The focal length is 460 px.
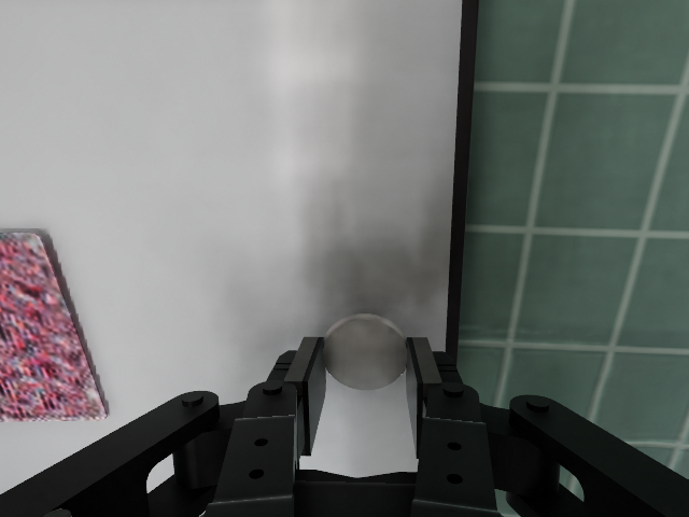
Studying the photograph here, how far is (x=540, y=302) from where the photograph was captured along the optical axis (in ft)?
0.560

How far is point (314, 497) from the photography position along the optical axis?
0.078m

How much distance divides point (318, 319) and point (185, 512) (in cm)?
8.4

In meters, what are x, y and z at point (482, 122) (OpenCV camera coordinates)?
(0.045, -0.044, 0.148)

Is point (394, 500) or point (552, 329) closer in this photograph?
point (394, 500)

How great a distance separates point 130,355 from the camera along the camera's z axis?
186 mm

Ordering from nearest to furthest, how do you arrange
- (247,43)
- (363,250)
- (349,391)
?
(247,43) → (363,250) → (349,391)

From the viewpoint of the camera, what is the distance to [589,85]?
0.141 meters

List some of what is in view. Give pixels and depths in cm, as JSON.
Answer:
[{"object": "round grey lid", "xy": [352, 338], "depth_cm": 15.0}]

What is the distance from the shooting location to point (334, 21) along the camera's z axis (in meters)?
0.134

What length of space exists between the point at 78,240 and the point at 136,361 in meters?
0.054

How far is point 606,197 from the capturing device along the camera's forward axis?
15.4 centimetres

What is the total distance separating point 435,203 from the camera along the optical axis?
154 mm

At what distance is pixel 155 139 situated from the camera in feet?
0.494

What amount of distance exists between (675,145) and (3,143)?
221 mm

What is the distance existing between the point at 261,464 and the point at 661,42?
0.157 metres

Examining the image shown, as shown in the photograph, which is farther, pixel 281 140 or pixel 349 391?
pixel 349 391

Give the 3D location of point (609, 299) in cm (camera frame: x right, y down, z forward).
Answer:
(9.8, 1.5, 16.9)
